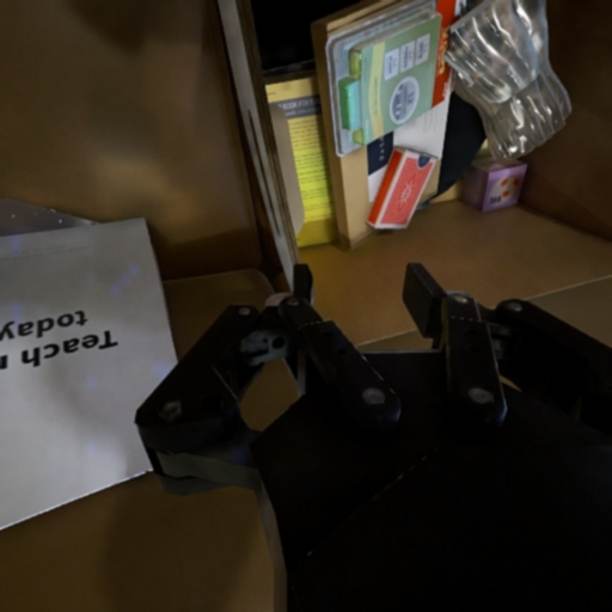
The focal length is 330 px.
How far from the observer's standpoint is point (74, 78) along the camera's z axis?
32.2 centimetres

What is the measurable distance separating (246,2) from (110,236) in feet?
1.04

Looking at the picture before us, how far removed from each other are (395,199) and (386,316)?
5.89 inches

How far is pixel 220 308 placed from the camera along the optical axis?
1.286 ft

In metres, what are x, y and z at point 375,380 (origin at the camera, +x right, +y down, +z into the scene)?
(0.017, 0.018, 0.080)

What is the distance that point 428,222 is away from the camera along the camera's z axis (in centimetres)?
48.8

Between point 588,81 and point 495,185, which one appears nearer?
point 588,81

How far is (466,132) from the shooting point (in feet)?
1.44

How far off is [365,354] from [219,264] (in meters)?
0.45

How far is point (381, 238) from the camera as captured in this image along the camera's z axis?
0.47 metres

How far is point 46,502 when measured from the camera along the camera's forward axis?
0.24m

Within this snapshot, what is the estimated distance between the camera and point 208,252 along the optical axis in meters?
0.49

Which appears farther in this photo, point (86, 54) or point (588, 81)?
point (588, 81)

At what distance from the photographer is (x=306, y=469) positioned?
2.68 inches

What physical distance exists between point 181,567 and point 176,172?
401mm

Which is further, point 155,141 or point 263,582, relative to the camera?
point 155,141

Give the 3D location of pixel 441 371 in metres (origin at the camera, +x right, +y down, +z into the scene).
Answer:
(0.039, 0.019, 0.094)
